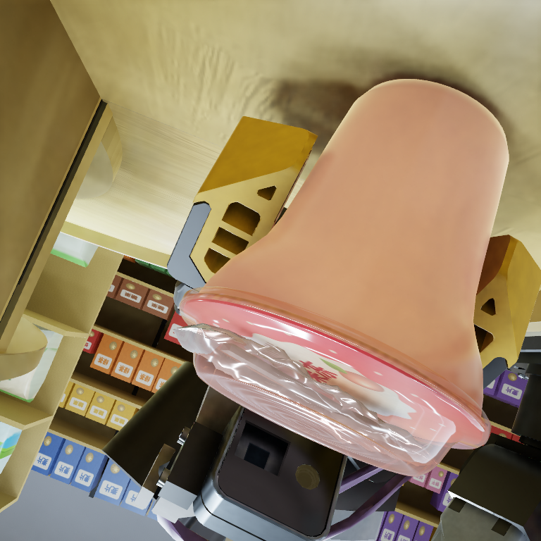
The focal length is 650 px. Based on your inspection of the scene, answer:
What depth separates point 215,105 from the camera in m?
0.27

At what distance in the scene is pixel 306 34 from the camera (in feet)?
0.61

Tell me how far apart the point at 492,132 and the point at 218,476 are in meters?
0.13

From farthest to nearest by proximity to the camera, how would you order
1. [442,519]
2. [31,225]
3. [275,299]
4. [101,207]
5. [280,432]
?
[101,207] → [442,519] → [31,225] → [280,432] → [275,299]

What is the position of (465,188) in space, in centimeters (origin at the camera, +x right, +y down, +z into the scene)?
(5.1, -2.1, 17.0)

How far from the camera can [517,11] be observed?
143 mm

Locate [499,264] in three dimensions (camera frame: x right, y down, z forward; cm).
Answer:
(6.5, -0.2, 18.6)

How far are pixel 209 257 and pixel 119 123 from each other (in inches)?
6.63

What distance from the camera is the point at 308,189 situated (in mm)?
179

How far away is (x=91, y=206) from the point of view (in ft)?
2.40

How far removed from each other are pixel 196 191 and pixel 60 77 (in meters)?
0.19

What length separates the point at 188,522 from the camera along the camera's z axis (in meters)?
0.30

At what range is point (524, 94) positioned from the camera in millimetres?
173

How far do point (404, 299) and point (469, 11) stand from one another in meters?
0.07

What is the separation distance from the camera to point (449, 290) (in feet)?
0.52

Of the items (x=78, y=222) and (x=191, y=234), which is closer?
(x=191, y=234)

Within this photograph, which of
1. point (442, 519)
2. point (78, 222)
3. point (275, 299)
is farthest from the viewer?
point (78, 222)

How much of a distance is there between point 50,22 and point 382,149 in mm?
143

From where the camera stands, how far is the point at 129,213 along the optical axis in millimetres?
669

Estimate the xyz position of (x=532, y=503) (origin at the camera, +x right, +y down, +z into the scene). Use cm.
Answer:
(18.7, 16.7, 46.5)

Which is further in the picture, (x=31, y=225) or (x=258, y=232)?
(x=31, y=225)

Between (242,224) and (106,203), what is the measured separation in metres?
0.49
